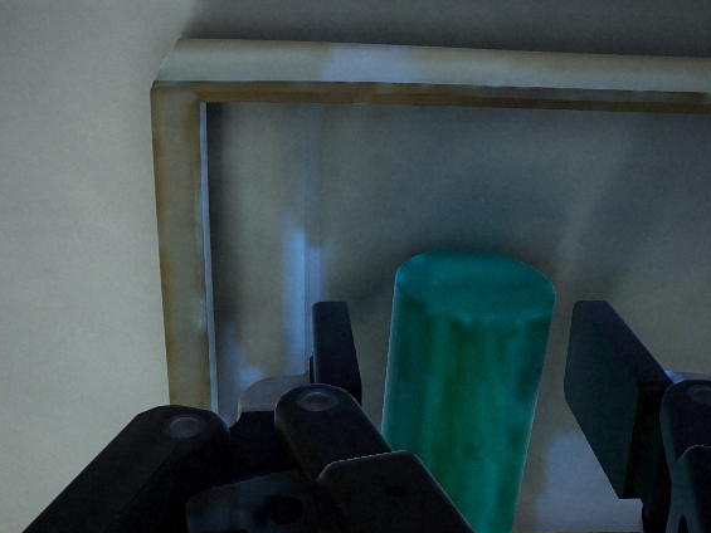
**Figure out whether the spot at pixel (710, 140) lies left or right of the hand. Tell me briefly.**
The answer is right.

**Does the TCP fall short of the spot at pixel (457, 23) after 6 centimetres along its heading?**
No.

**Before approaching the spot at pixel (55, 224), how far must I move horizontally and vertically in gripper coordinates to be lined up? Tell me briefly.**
Move 8.6 centimetres left and 1.5 centimetres up.

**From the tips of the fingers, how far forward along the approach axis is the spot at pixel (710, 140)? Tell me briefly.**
Still 1.3 centimetres.

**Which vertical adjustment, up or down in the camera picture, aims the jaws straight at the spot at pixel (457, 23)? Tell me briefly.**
Camera frame says up.

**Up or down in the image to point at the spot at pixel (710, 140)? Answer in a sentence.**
Shift up, then it points at the spot at pixel (710, 140).

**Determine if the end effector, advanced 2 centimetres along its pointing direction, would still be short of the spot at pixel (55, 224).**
Yes.

